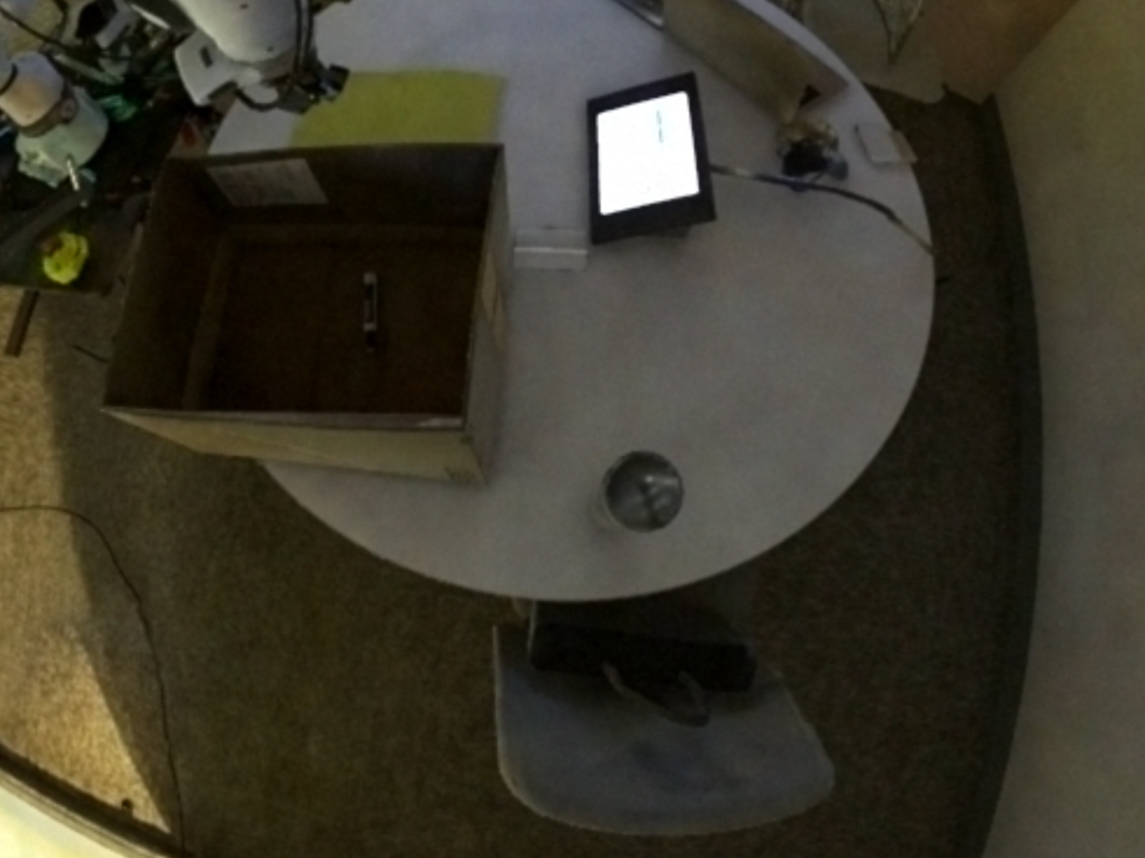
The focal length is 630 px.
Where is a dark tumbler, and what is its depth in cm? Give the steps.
Pixel: (629, 494)
Endpoints: (595, 492), (684, 492)
Size in pixels = 684 - 595 = 89 px
Physical size ≈ 9.2 cm
Distance = focal length × physical size / size in pixels = 630 × 9.2 / 89 = 65.1 cm
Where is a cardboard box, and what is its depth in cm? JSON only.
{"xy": [260, 361], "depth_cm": 86.8}
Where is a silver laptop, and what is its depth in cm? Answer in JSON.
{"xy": [793, 66], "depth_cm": 84.0}
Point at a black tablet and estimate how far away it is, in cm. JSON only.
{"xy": [657, 132], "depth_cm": 89.9}
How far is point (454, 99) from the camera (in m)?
0.970
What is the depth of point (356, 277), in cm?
90.3
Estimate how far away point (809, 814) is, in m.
1.468
